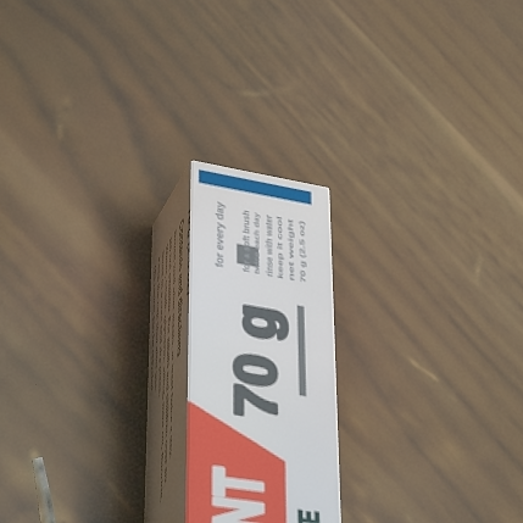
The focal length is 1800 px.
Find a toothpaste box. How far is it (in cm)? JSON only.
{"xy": [271, 307], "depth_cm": 39.1}
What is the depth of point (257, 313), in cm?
38.8
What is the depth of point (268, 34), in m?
0.47
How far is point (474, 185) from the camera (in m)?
0.47
